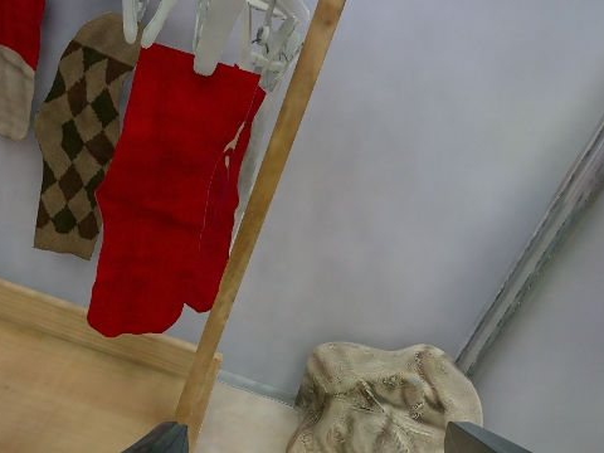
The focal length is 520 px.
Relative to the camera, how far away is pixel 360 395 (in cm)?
57.5

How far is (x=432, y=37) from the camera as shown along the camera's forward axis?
1.688ft

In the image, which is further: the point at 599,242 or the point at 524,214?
the point at 524,214

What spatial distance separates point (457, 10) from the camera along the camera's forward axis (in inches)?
19.82

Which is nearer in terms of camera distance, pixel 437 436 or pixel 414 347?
pixel 437 436

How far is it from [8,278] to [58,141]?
0.738ft

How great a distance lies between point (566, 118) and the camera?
54.0cm

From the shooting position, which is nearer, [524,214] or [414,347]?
[524,214]

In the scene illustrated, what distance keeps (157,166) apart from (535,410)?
17.50 inches

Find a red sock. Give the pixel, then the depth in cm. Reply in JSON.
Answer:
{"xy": [155, 247], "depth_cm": 31.4}

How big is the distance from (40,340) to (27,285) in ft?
0.32

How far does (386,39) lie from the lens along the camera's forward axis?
20.37 inches

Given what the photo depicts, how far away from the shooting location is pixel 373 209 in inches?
23.32

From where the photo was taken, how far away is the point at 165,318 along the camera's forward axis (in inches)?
13.29

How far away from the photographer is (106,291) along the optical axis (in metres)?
0.30

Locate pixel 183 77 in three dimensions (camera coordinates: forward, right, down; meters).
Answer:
(0.258, -0.059, -0.074)

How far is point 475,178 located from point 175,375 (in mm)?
416

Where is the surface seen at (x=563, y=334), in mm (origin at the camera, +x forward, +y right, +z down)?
(517, 257, 106)

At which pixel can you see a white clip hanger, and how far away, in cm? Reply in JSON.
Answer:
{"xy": [278, 43], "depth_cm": 34.5}
